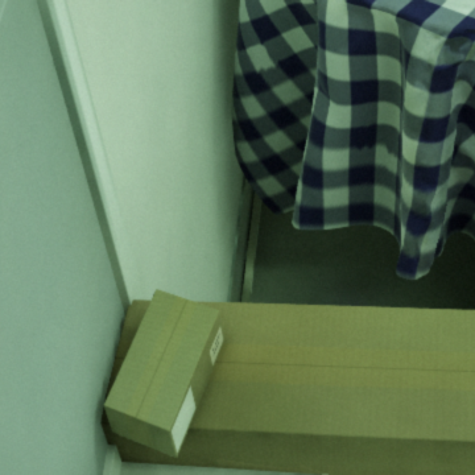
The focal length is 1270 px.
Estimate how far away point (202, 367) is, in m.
1.290
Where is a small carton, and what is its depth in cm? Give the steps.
Location: (180, 335)
Edges: (136, 441), (193, 300)
Span in pixels = √((193 − 136)² + (441 − 300)²) = 152 px
Physical span ≈ 15.9 cm
Distance = focal length × physical span ÷ span in pixels = 1270 × 15.9 ÷ 152 = 132.8 cm
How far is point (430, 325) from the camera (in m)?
1.313
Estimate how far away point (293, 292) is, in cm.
240.9
